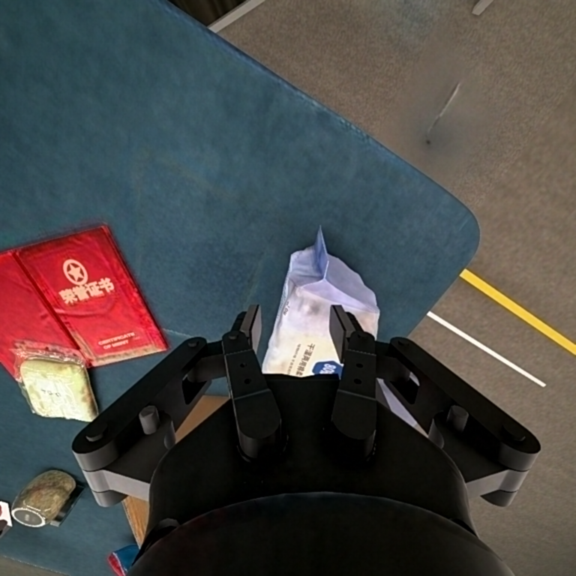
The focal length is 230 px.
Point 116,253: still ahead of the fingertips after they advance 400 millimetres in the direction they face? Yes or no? no
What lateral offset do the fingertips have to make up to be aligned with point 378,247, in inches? right 4.8 inches
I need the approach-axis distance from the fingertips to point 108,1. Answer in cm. 19.7 centimetres
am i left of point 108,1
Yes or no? no
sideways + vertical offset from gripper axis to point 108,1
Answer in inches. left 7.8 inches, up 10.8 inches
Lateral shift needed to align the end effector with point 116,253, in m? left 0.256 metres
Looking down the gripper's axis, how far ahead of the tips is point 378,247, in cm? 18.5 centimetres
